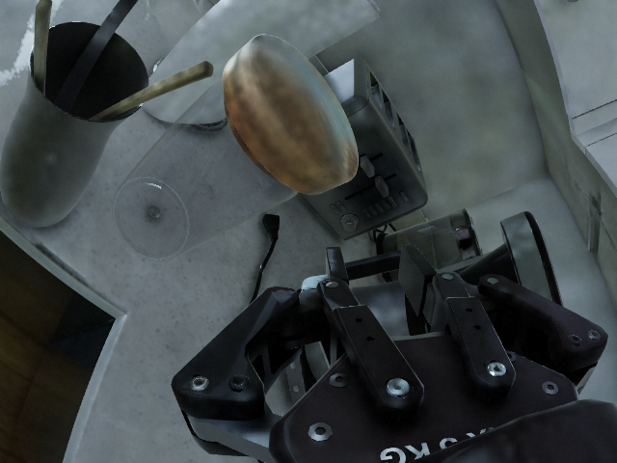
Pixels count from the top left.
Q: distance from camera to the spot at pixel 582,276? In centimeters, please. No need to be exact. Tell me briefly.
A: In this image, the depth of the spot at pixel 582,276 is roughly 54 cm.
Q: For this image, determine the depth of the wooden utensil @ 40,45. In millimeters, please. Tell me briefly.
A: Relative to the camera, the wooden utensil @ 40,45 sits at a depth of 85 mm.
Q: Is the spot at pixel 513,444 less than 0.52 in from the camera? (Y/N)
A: N
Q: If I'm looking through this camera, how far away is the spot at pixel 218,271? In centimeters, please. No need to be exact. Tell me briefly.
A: The depth of the spot at pixel 218,271 is 37 cm.
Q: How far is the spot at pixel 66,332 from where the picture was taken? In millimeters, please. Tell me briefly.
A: The spot at pixel 66,332 appears at a camera distance of 480 mm.
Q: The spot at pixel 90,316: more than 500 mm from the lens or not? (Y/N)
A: N
